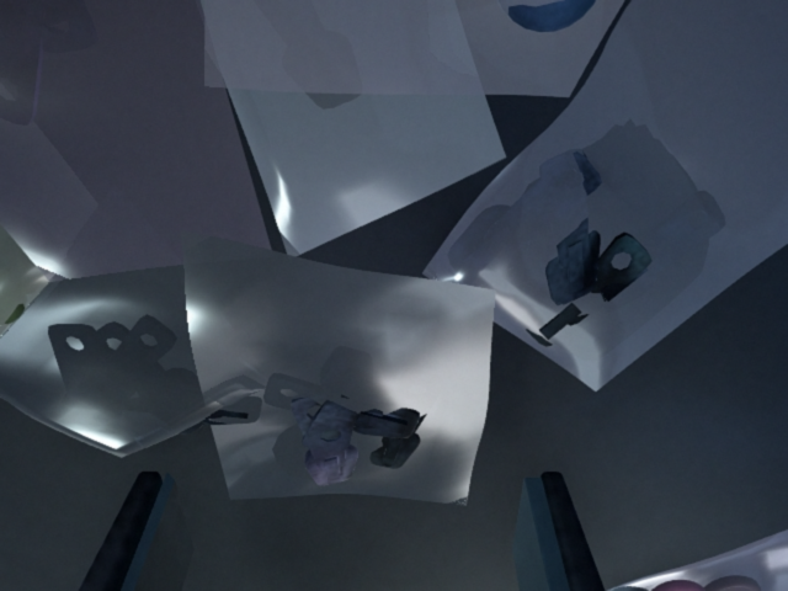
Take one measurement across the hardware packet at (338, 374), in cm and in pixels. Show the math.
Real size ≈ 5.2 cm
Opposite edges: (194, 364), (488, 385)
Apparent size = √((488 − 194)² + (385 − 364)²) = 295 px
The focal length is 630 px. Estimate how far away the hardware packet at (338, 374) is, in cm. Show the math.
Depth = focal length × real size / apparent size = 630 × 5.2 / 295 = 11.1 cm
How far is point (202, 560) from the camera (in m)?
0.15
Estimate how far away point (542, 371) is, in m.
0.12
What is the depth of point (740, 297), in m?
0.12
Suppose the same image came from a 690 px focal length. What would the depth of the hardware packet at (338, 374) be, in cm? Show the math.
Depth = focal length × real size / apparent size = 690 × 5.2 / 295 = 12.2 cm
